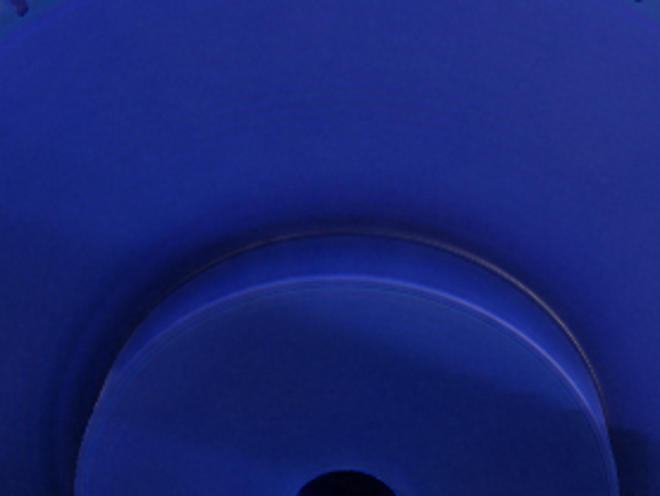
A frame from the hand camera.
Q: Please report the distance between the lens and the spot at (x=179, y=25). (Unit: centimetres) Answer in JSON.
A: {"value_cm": 12.7}
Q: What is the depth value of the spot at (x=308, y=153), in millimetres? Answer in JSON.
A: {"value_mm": 132}
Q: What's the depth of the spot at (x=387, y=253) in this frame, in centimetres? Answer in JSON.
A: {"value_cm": 13.1}
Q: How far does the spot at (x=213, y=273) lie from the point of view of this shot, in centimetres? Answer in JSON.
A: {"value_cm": 13.5}
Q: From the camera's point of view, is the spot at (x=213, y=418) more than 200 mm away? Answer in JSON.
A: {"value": false}
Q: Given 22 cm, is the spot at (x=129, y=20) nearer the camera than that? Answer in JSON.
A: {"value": true}
